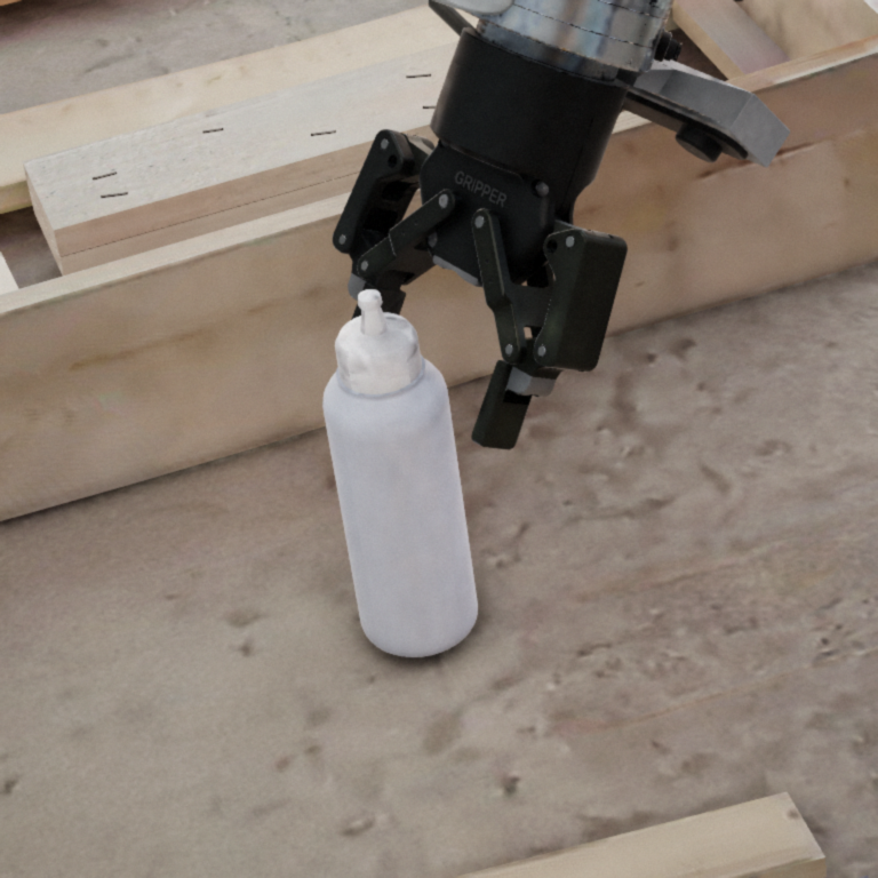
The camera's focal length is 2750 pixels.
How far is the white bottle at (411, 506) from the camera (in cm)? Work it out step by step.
Real size ~ 5.4 cm
Edges: (342, 517), (462, 499)
Apparent size = sqrt((462 - 342)**2 + (517 - 499)**2) = 121 px
Depth = focal length * real size / apparent size = 2750 * 5.4 / 121 = 122.7 cm
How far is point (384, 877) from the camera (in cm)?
115.9
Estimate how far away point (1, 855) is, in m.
1.194
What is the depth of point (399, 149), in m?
1.210
